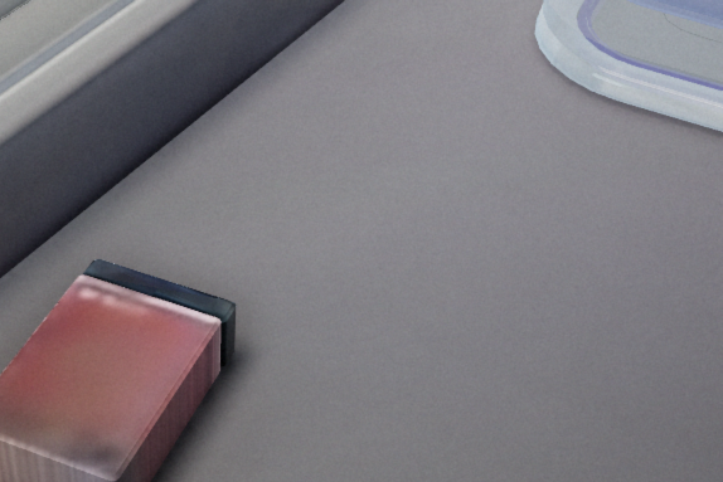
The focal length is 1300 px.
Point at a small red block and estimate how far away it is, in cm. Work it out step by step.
Pixel: (102, 404)
Opposite edges: (27, 339), (178, 436)
Size in the image = √((178 − 27)² + (436 − 339)²) = 179 px
Physical size ≈ 2.8 cm
Depth = focal length × physical size / size in the image = 1300 × 2.8 / 179 = 20.3 cm
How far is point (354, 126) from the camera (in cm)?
26.7
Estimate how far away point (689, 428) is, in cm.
21.2
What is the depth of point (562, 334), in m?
0.226
